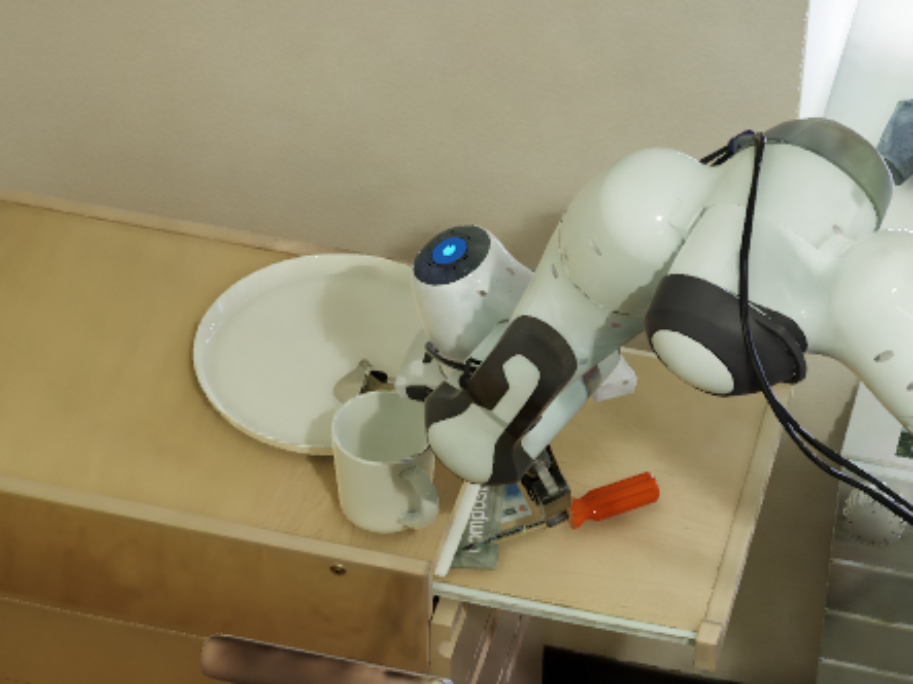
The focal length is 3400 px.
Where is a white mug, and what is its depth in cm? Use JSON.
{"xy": [396, 474], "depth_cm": 293.5}
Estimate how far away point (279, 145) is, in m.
3.331
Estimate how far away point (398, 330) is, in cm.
318.3
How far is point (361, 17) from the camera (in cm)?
319.3
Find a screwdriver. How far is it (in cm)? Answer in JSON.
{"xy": [644, 493], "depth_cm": 305.2}
